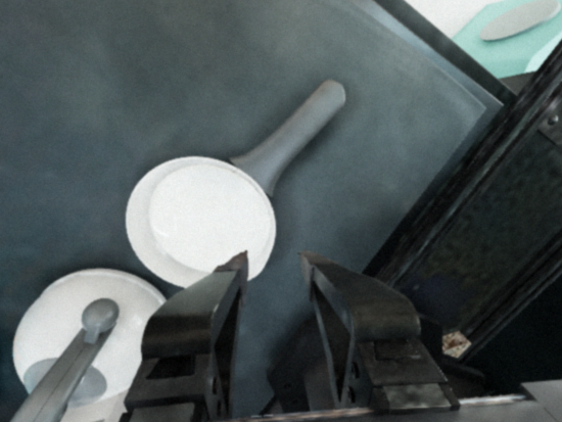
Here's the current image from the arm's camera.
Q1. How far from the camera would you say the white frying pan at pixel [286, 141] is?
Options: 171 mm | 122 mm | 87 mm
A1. 171 mm

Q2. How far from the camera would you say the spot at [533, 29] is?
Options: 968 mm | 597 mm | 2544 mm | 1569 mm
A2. 597 mm

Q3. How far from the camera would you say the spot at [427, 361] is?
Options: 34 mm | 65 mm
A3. 65 mm

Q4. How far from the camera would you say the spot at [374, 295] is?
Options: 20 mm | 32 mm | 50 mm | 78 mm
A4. 78 mm

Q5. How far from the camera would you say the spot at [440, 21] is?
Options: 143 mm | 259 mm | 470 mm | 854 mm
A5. 854 mm

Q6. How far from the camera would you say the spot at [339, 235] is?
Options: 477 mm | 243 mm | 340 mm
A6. 243 mm

